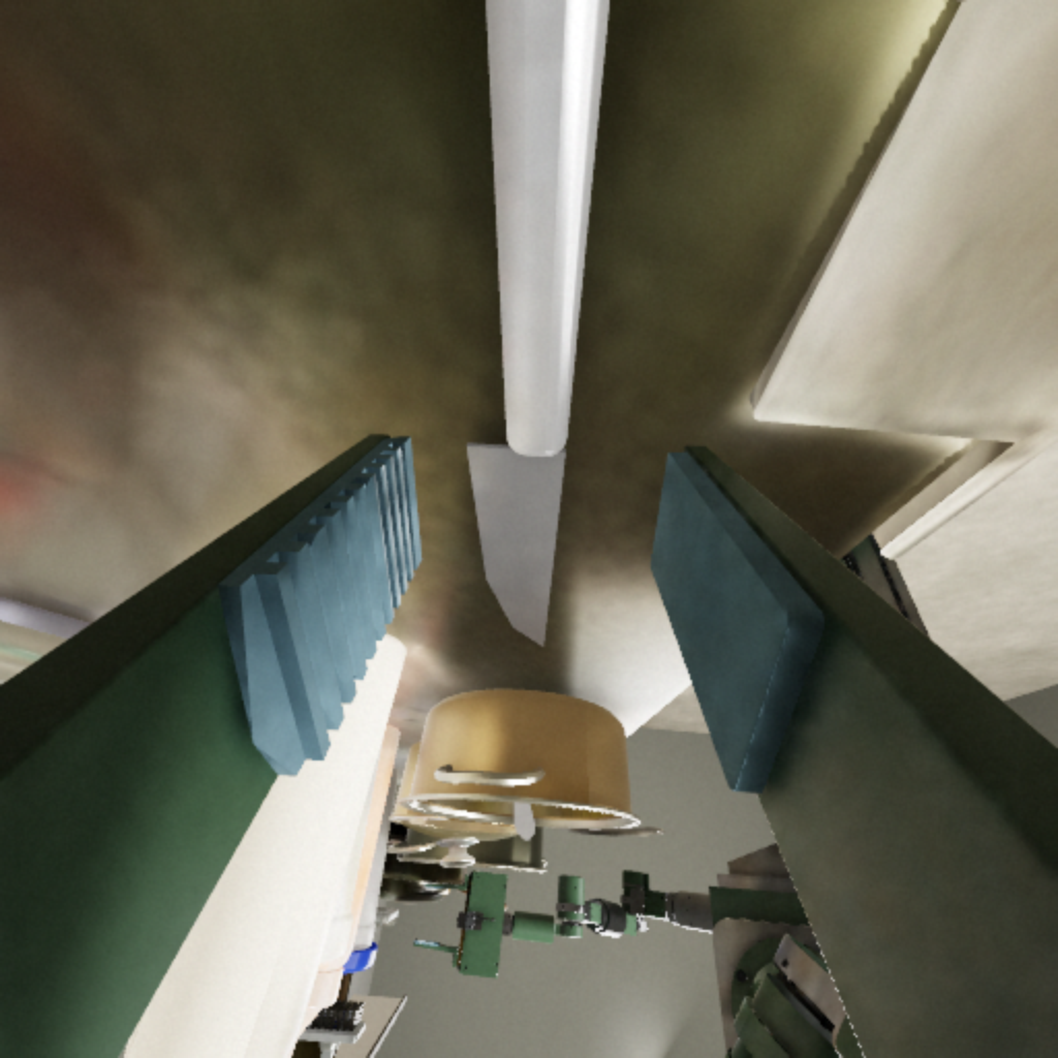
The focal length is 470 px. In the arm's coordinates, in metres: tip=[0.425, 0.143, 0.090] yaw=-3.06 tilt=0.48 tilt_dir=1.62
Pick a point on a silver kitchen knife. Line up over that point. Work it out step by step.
Silver kitchen knife: pixel (538, 73)
Where the gripper would land: (547, 331)
Offset right in the picture ≈ -0.002 m
Offset up in the picture ≈ 0.047 m
Picture right, in the arm's axes = (cos(yaw), sin(yaw)) = (cos(-3.06), sin(-3.06)) = (-0.997, -0.082)
Picture up, in the arm's axes = (-sin(yaw), cos(yaw)) = (0.082, -0.997)
Move = offset right * picture right + offset up * picture up = -0.002 * (-0.997, -0.082) + 0.047 * (0.082, -0.997) = (0.006, -0.047) m
Goal = tip + move = (0.425, 0.143) + (0.006, -0.047) = (0.431, 0.096) m
Length of the move = sqrt(0.006^2 + (-0.047)^2) = 0.047 m
Already lined up (within 0.02 m)? 0.047 >= 0.02, so no
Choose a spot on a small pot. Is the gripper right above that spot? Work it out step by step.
Small pot: pixel (461, 757)
Where the gripper would land: (547, 331)
Offset right in the picture ≈ -0.055 m
Offset up in the picture ≈ -0.336 m
Picture right, in the arm's axes = (cos(yaw), sin(yaw)) = (cos(-3.06), sin(-3.06)) = (-0.997, -0.082)
Picture up, in the arm's axes = (-sin(yaw), cos(yaw)) = (0.082, -0.997)
Move = offset right * picture right + offset up * picture up = -0.055 * (-0.997, -0.082) + (-0.336) * (0.082, -0.997) = (0.027, 0.340) m
Goal = tip + move = (0.425, 0.143) + (0.027, 0.340) = (0.452, 0.483) m
Length of the move = sqrt(0.027^2 + 0.340^2) = 0.341 m
Lined up (within 0.02 m)? 0.341 >= 0.02, so no
